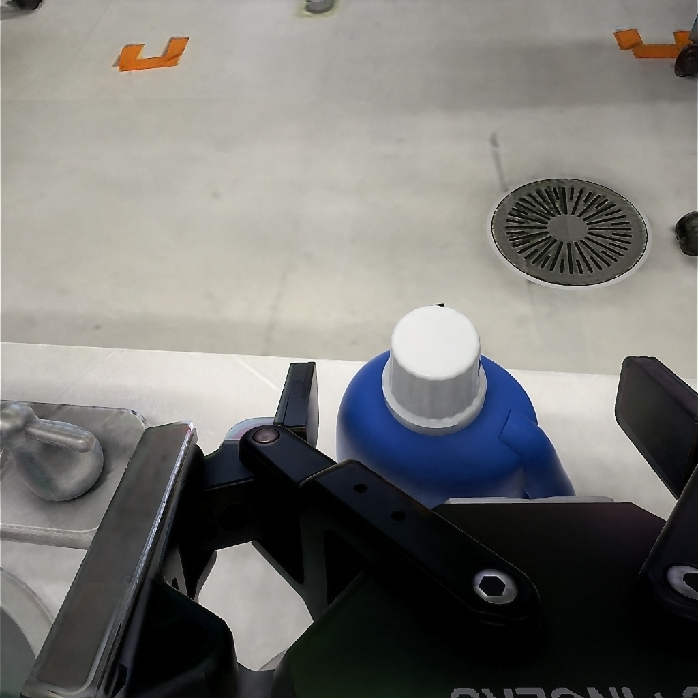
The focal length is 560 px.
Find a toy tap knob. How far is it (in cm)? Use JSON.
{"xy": [54, 472], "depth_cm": 21.0}
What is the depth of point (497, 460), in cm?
13.3
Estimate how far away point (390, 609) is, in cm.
7.9
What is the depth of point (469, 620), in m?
0.071
